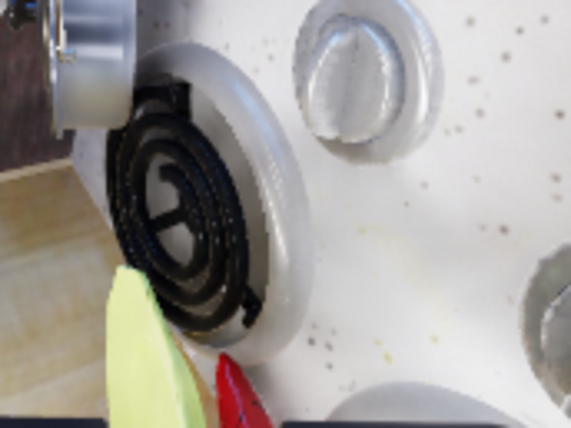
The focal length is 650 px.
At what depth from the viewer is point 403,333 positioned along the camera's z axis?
210 mm

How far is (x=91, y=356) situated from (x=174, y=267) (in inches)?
2.59

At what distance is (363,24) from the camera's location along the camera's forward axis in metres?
0.175

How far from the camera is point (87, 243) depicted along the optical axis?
0.338m

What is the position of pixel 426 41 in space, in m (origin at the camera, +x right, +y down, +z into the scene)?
(0.036, -0.046, 0.169)

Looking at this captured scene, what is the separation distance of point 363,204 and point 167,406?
3.32 inches

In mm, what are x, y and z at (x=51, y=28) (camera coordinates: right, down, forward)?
(-73, -58, 189)

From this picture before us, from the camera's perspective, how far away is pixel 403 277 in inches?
8.01

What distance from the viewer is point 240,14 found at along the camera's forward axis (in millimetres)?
226

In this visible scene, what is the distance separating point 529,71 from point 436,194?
43mm

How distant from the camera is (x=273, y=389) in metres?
0.272

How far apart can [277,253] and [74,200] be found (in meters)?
0.172

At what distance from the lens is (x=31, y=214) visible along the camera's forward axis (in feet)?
1.104

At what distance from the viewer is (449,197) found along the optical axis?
183 millimetres
